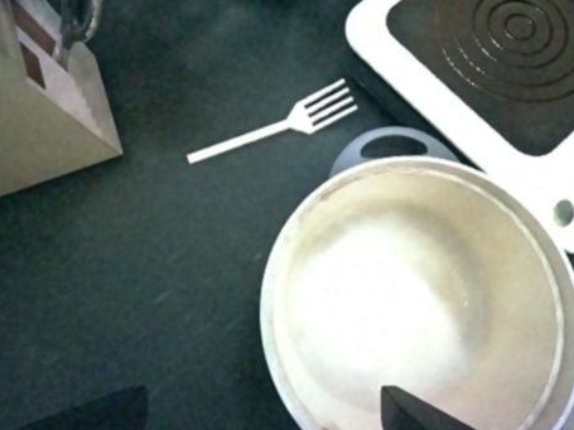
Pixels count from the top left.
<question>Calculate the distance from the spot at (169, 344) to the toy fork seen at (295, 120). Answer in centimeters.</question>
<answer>14.9</answer>
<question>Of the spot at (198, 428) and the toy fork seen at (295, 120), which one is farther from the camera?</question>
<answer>toy fork seen at (295, 120)</answer>
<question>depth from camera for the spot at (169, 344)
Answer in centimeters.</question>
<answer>15.5</answer>
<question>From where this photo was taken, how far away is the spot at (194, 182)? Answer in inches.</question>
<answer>6.9</answer>
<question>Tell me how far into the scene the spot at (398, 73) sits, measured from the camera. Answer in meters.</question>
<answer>0.145</answer>
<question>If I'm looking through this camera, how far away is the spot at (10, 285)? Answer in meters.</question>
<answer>0.169</answer>
